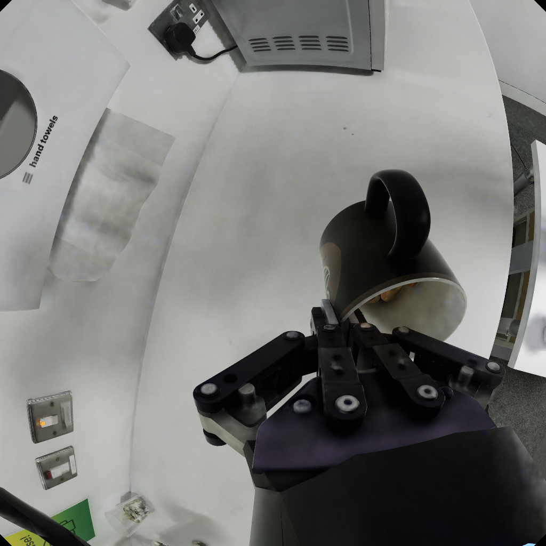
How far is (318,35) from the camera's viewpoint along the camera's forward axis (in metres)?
0.313

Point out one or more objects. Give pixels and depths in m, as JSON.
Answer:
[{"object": "glass", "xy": [135, 506], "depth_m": 0.378}, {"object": "black mug", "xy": [376, 254], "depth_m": 0.136}, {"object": "black plug", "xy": [179, 34], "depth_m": 0.265}]

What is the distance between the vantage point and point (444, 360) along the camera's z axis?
0.089 m

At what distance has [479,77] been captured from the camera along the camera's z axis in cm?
31.0

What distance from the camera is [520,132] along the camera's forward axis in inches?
37.55

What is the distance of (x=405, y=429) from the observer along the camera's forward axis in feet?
0.192

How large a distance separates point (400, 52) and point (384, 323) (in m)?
0.567

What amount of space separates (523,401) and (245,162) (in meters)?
1.743

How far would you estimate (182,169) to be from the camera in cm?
43.0

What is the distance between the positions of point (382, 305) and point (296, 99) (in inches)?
16.46

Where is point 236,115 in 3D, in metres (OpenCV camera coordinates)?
(-0.073, -0.315, 0.453)

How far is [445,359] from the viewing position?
0.089 m

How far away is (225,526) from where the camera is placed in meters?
0.363

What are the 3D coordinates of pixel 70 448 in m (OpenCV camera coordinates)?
(-0.351, 0.304, 0.280)

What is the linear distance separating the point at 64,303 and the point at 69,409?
0.178 m

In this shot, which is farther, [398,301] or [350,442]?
[398,301]

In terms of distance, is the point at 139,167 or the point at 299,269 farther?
the point at 299,269

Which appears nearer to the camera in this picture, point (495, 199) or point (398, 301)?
point (398, 301)
